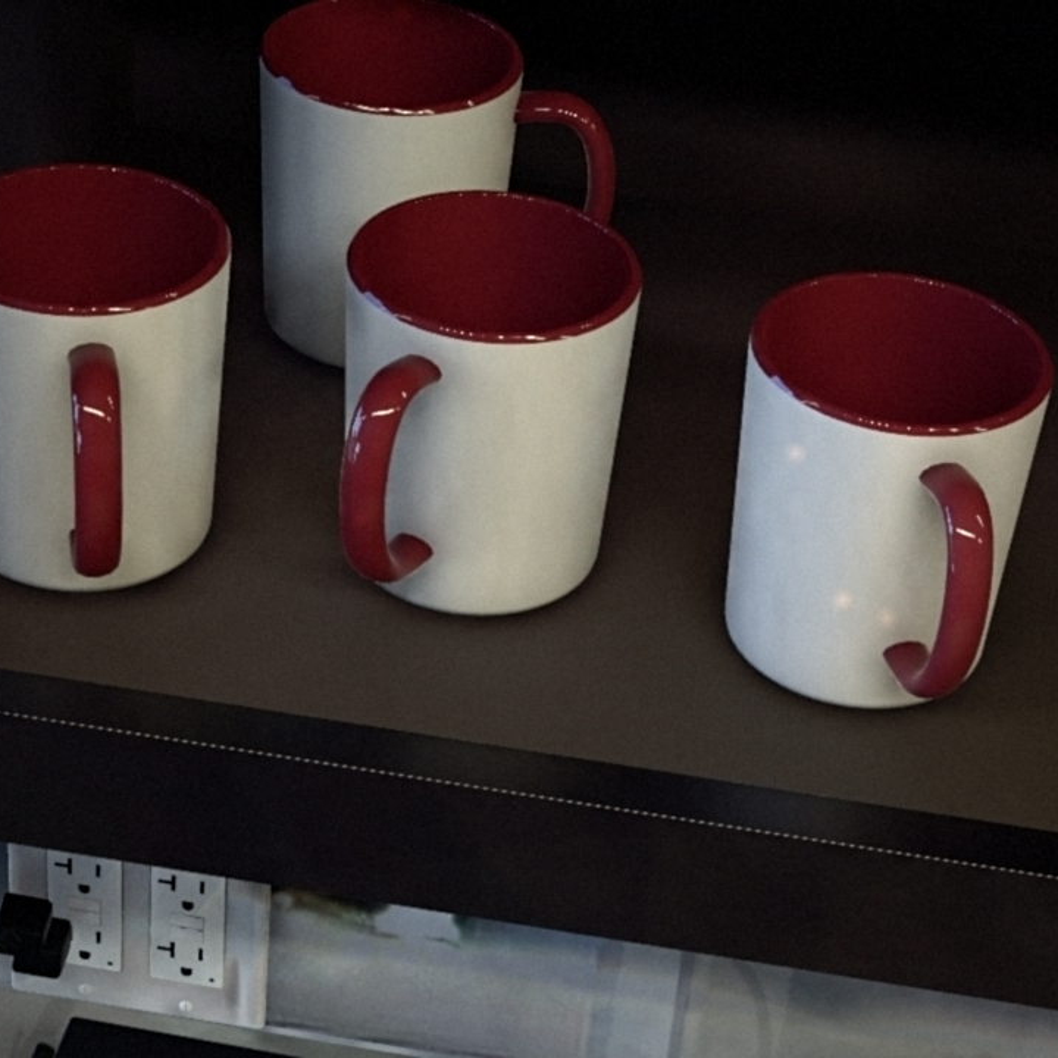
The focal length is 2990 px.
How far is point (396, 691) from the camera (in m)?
0.824
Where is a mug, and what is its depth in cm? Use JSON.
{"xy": [870, 529], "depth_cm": 79.3}
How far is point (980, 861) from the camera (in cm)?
78.4
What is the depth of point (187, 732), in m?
0.803
